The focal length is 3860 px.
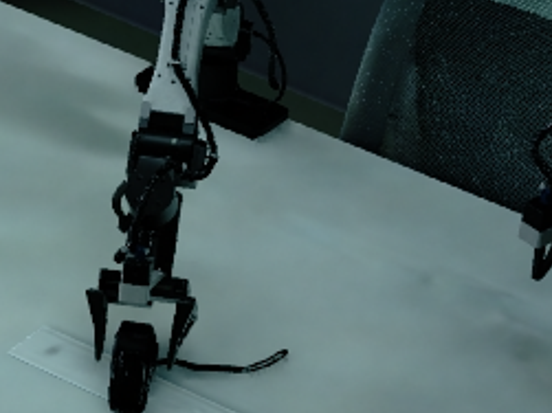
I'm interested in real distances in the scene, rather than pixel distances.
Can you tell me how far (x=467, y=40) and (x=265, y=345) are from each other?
0.57 metres

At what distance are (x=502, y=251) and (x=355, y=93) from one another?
33.0cm

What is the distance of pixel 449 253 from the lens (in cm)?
465.3

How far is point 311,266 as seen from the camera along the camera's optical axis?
460.7 cm

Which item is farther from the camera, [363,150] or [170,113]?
[363,150]

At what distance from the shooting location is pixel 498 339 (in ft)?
14.78

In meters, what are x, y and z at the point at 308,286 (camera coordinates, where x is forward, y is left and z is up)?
(4.571, -0.039, -0.095)

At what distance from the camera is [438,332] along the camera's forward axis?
4508mm

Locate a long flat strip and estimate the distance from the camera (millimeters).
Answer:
(190, 411), 4336 millimeters

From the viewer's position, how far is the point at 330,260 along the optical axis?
4.62 m

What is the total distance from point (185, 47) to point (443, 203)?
1.558 ft

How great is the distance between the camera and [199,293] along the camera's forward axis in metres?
4.54

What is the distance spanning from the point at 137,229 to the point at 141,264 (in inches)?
1.58

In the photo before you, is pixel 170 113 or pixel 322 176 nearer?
pixel 170 113

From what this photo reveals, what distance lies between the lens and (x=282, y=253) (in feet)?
15.18

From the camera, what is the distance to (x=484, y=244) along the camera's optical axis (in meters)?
4.67

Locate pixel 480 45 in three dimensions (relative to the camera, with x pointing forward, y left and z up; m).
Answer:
(4.803, -0.254, 0.201)
